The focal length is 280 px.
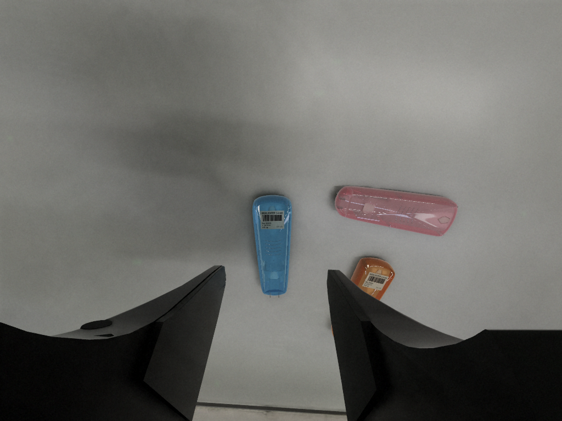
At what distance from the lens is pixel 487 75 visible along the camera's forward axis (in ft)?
0.569

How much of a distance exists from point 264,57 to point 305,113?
0.135 ft

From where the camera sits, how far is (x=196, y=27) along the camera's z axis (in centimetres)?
16.1

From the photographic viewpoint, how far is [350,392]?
10.0 centimetres

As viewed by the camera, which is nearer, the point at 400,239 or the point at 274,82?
the point at 274,82

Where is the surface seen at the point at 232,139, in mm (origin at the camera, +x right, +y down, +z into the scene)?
(-32, -48, 189)

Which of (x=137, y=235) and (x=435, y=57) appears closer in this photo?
(x=435, y=57)

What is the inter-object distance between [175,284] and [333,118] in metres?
0.185

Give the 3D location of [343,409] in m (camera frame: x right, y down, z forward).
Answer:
(0.071, 0.226, 0.319)

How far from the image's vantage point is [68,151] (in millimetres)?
191

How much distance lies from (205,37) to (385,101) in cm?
11.6

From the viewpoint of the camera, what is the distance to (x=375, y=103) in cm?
18.0

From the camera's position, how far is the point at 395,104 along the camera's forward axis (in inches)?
7.10

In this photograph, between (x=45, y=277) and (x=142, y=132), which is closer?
(x=142, y=132)

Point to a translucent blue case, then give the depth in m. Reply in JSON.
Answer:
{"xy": [268, 254], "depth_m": 0.212}

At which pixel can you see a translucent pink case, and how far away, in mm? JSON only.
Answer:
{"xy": [399, 203], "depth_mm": 195}

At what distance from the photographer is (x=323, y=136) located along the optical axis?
0.618ft

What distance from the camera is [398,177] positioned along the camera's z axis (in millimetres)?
201

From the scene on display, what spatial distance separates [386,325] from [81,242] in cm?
23.6
